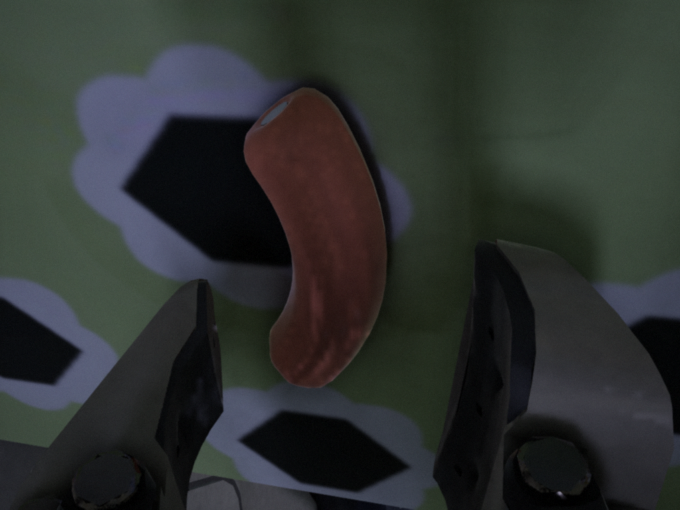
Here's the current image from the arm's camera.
Of point (133, 368) and point (0, 460), the one nearer the lens is point (133, 368).
Of point (159, 380) and point (564, 360), the one nearer the lens is point (564, 360).
Seen from the camera, point (592, 325) lies at a depth of 8.1 cm.
